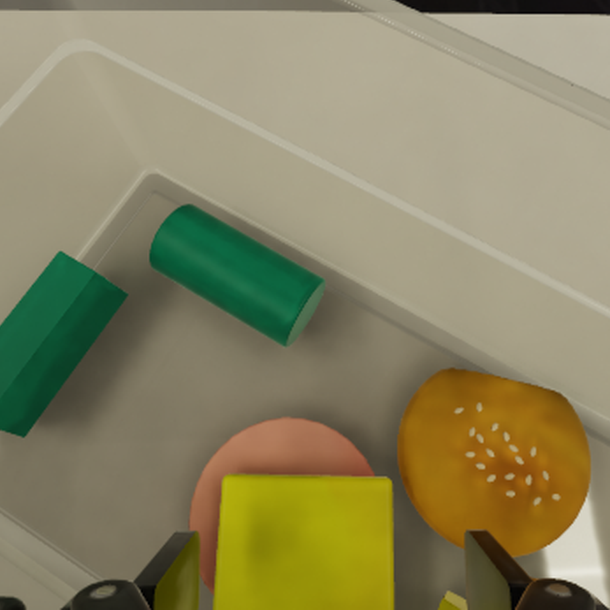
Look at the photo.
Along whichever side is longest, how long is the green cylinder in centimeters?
6.3 centimetres
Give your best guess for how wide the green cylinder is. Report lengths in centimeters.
2.8 centimetres
